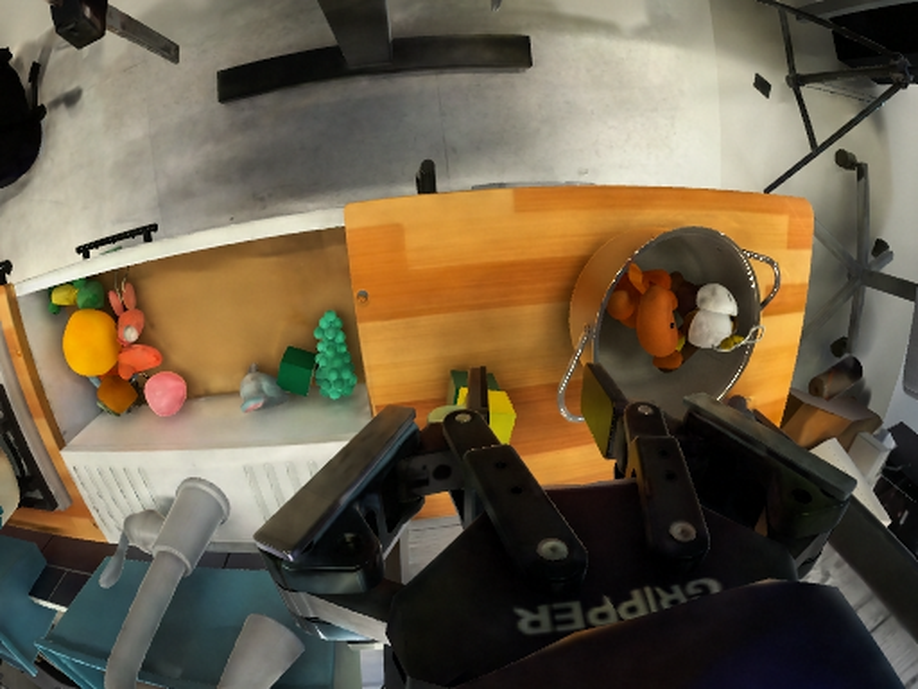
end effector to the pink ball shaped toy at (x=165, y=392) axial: 0.140 m.
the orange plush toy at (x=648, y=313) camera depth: 0.223 m.
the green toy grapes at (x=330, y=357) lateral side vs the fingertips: Left.
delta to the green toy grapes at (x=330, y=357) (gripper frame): Left by 0.136 m, down by 0.060 m, forward by 0.174 m.
